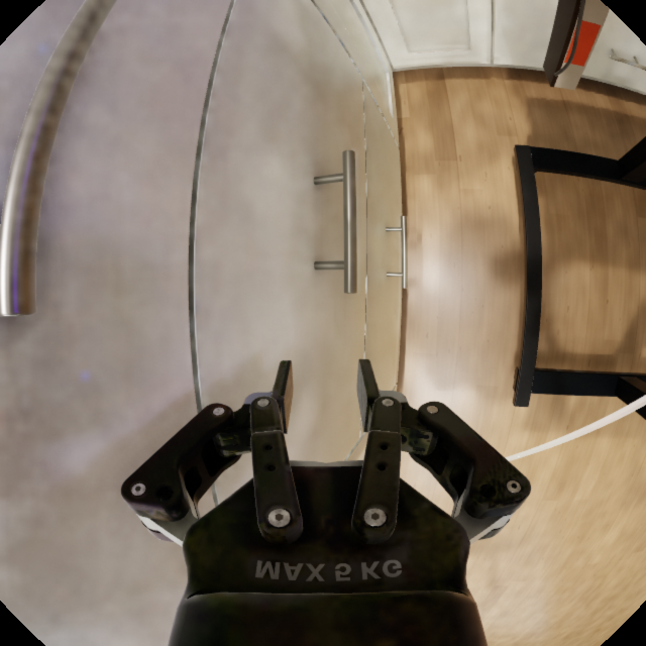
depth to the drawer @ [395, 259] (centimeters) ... 58.9
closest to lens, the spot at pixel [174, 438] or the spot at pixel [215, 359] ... spot at pixel [174, 438]
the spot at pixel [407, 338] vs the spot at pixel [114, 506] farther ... spot at pixel [407, 338]
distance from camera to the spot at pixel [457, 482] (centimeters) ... 9.6
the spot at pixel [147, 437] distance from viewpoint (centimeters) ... 11.3
